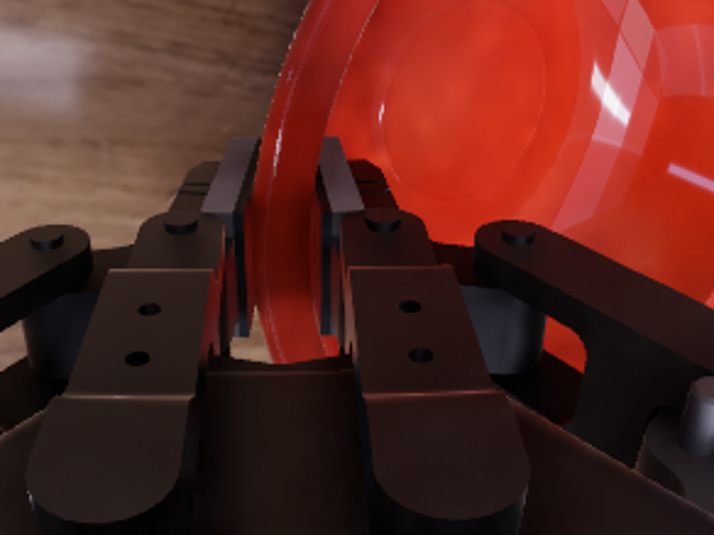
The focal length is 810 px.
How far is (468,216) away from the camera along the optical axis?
0.222 metres

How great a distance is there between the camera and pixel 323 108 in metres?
0.123

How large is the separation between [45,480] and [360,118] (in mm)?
144

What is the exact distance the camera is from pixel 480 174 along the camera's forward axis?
218mm

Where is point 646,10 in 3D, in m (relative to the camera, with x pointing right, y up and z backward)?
(0.082, 0.069, -0.209)

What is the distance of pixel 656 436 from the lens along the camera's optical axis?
0.085 metres

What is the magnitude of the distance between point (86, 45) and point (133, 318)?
96mm

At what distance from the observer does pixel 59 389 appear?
109 millimetres

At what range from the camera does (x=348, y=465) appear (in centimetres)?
7.3

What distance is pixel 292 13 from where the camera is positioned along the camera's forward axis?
177 mm

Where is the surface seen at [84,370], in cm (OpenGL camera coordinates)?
(-2.5, -1.0, -7.4)

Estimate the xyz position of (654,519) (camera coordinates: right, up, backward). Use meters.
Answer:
(0.026, -0.022, -0.066)

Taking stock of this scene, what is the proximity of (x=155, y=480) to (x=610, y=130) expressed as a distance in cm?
20.2

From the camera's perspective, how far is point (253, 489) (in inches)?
2.74

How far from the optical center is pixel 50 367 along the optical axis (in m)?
0.110
